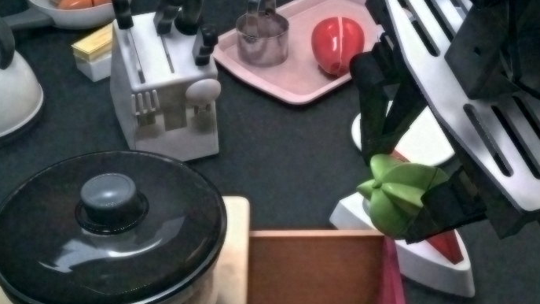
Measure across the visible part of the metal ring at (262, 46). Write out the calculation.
Physical size ≈ 5.5 cm
Edge pixels: (236, 25), (289, 25)
Apparent size = 289 - 236 = 53 px
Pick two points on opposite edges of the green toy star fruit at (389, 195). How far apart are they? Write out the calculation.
Physical size ≈ 4.4 cm
Edge pixels: (378, 230), (402, 160)
Apparent size = √((402 - 378)² + (230 - 160)²) = 74 px
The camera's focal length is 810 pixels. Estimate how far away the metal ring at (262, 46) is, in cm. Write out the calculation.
Distance = focal length · physical size / apparent size = 810 · 5.5 / 53 = 84.1 cm
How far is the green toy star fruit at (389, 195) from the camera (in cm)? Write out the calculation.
Distance = focal length · physical size / apparent size = 810 · 4.4 / 74 = 48.2 cm
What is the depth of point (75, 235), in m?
0.397
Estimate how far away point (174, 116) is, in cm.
69.8
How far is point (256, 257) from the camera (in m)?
0.533
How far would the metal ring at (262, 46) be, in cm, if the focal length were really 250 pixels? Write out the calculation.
Distance = focal length · physical size / apparent size = 250 · 5.5 / 53 = 25.9 cm
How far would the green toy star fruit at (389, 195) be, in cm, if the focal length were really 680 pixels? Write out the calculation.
Distance = focal length · physical size / apparent size = 680 · 4.4 / 74 = 40.4 cm
